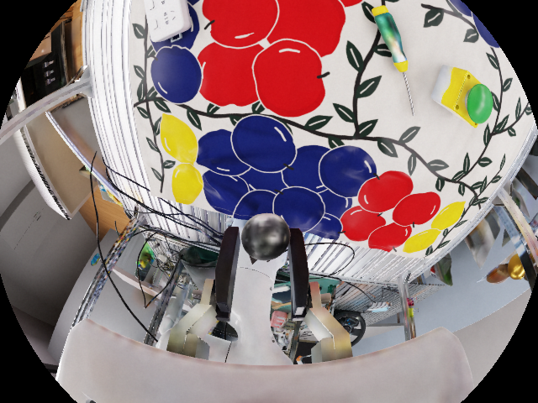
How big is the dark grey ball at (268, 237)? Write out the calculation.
Real size: about 3.0 cm
Edges: (241, 237), (290, 237)
Apparent size = 290 - 241 = 49 px
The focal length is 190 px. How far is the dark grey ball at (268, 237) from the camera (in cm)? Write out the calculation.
Distance = focal length * real size / apparent size = 190 * 3.0 / 49 = 11.6 cm
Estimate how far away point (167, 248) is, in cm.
81.1
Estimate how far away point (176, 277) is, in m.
0.677
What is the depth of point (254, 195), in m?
0.421
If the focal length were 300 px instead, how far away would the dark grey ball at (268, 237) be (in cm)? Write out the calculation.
Distance = focal length * real size / apparent size = 300 * 3.0 / 49 = 18.4 cm
